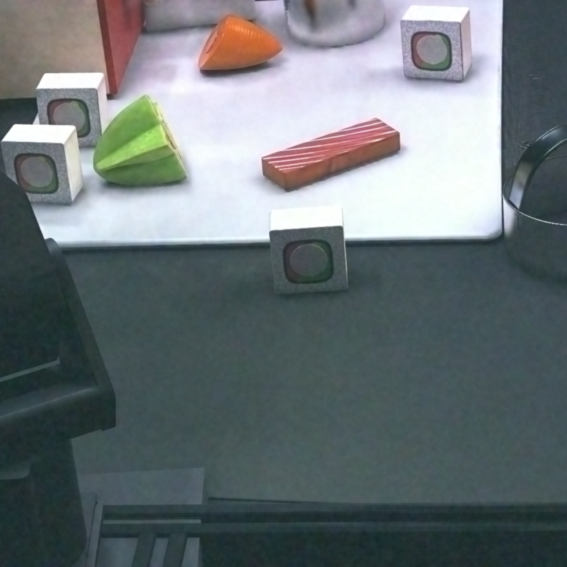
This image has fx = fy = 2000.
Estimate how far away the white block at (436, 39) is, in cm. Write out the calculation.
True size ≈ 4.2 cm
Endpoints: (436, 6), (436, 78)
Size in the image = 78 − 6 = 72 px
Distance from the camera = focal length × true size ÷ size in the image = 2000 × 4.2 ÷ 72 = 116.7 cm
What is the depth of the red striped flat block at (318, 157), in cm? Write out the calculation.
True size ≈ 7.8 cm
Endpoints: (265, 176), (397, 131)
Size in the image = √((397 − 265)² + (176 − 131)²) = 139 px
Distance from the camera = focal length × true size ÷ size in the image = 2000 × 7.8 ÷ 139 = 112.2 cm
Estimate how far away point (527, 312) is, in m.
0.96
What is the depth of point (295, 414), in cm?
90.8
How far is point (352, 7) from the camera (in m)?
1.23
